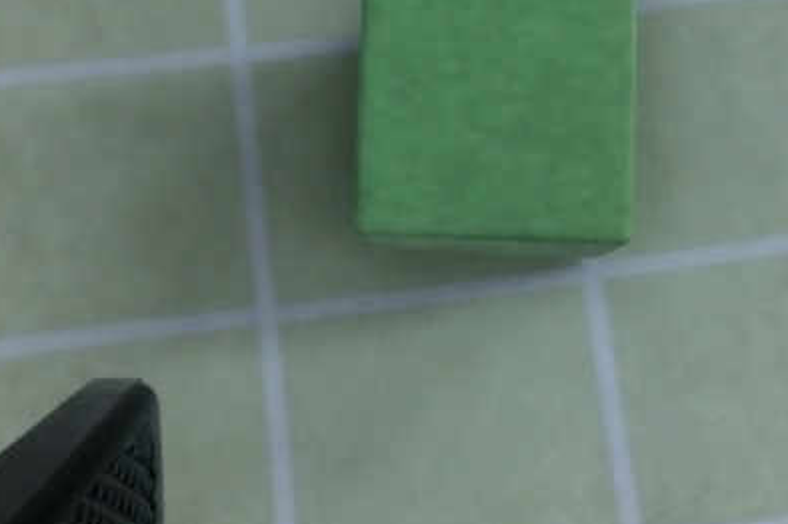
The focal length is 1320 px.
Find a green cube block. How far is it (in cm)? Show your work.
Pixel: (545, 119)
Opposite edges: (358, 104), (633, 115)
Size in pixels = √((633 - 358)² + (115 - 104)²) = 275 px
True size ≈ 3.4 cm
Depth = focal length · true size / size in pixels = 1320 · 3.4 / 275 = 16.3 cm
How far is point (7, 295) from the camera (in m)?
0.189
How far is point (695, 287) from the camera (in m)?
0.193
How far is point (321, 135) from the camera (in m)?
0.195
